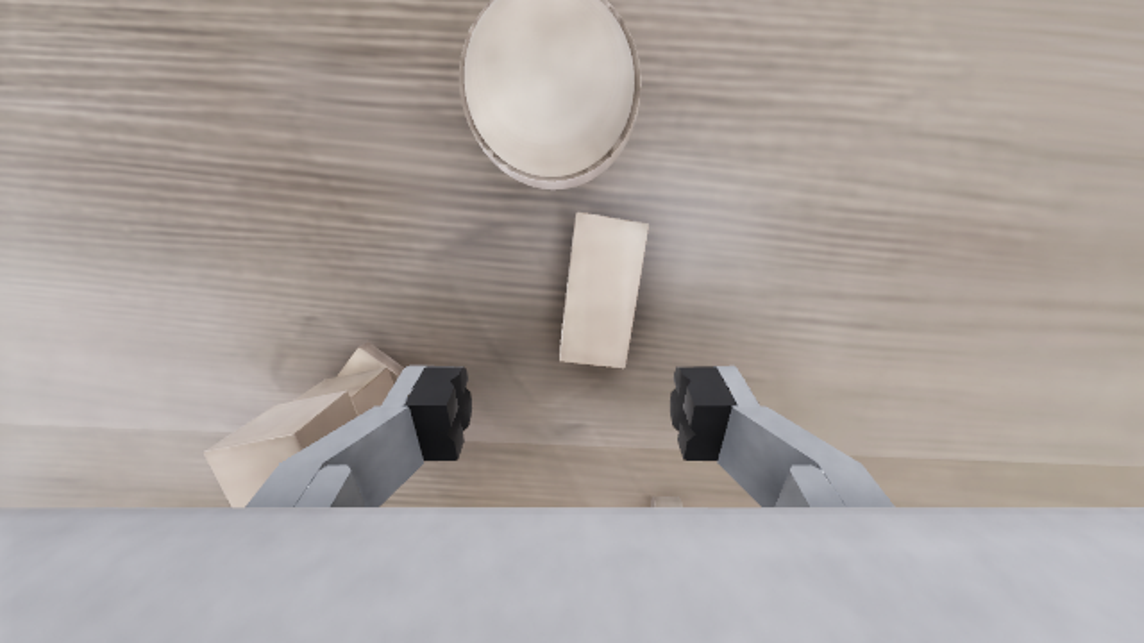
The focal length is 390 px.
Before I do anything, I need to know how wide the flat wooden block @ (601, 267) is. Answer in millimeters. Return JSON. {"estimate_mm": 28}
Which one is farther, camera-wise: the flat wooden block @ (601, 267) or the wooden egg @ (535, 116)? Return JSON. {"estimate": "flat wooden block"}
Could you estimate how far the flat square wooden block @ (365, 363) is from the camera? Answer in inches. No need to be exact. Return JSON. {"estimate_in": 7}
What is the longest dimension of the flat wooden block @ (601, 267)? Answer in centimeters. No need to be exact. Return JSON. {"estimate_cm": 6}
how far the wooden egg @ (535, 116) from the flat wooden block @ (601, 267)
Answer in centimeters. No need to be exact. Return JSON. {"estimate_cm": 8}
